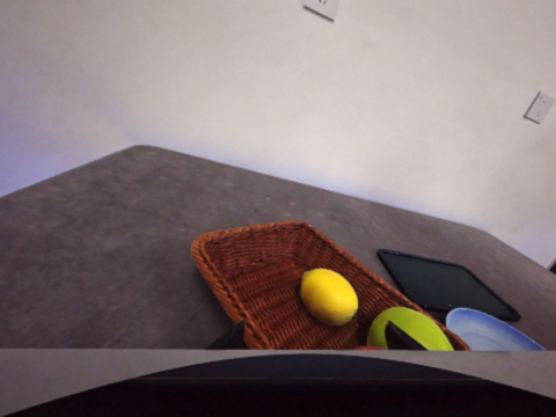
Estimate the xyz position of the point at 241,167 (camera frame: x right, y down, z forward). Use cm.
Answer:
(-10.8, -13.5, 77.1)

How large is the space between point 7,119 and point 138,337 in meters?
0.802

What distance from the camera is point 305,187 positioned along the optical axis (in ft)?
2.524

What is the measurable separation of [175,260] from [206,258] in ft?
0.340

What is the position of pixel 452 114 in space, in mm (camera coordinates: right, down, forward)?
(616, -332, 715)

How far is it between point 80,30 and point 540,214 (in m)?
1.807

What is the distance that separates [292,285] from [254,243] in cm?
8.0

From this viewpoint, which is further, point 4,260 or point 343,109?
point 343,109

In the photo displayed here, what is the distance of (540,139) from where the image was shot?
2.504ft

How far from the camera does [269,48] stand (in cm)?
63.3

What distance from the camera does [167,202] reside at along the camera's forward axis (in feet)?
1.516

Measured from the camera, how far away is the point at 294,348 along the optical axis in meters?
0.237

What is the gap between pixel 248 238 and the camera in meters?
0.327

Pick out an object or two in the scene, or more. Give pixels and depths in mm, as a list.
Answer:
- yellow lemon (333, 289): 249 mm

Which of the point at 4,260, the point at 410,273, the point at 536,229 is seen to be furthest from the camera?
the point at 536,229

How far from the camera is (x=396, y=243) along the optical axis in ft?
1.816

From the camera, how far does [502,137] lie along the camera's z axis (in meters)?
0.755

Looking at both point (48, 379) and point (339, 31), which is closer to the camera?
point (48, 379)
